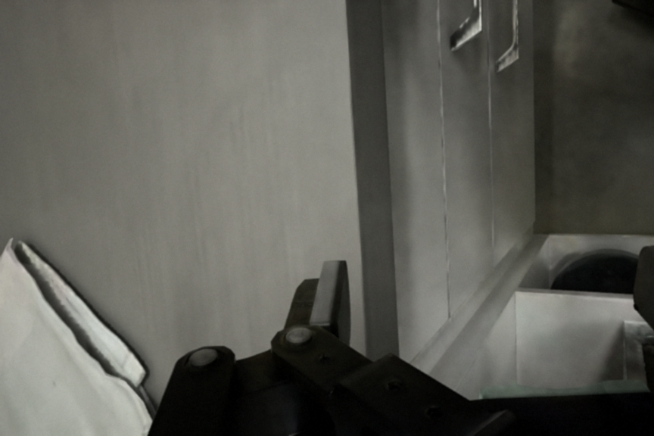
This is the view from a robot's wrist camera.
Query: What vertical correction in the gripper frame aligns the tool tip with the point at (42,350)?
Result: down: 11.3 centimetres
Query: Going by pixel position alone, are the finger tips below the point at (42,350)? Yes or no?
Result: no
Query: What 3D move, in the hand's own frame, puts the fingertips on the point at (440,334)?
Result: right: 2.1 centimetres, down: 17.8 centimetres, forward: 23.2 centimetres
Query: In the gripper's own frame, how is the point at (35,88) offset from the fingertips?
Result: left: 22.9 centimetres, up: 3.7 centimetres, forward: 16.2 centimetres
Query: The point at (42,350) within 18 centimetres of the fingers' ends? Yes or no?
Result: no
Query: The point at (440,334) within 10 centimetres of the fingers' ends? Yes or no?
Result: no
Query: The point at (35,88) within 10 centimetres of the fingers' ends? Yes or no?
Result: no
